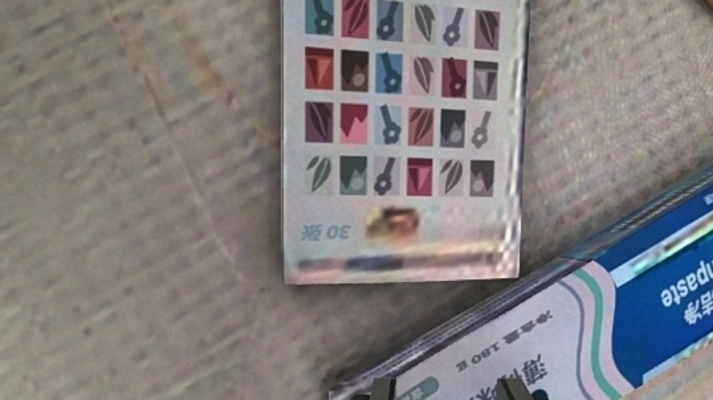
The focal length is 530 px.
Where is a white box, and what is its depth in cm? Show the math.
Position in the image: (359, 122)
Edge pixels: (281, 109), (525, 109)
Span in the image = 525 − 281 = 244 px
Actual span ≈ 9.8 cm
Distance = focal length × actual span ÷ span in the image = 530 × 9.8 ÷ 244 = 21.3 cm
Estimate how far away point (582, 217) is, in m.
0.248
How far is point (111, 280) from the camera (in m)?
0.207
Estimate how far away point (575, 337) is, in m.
0.217
